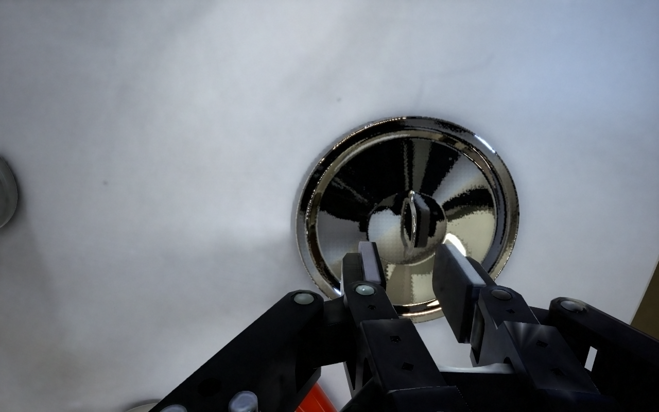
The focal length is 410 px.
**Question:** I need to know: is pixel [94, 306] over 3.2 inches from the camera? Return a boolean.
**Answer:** True

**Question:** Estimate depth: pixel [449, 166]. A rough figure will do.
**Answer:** 7 inches.

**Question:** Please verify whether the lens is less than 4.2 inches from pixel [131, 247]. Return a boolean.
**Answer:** False

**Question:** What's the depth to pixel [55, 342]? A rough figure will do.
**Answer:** 8 inches.

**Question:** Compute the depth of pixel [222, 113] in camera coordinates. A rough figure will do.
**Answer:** 7 inches.

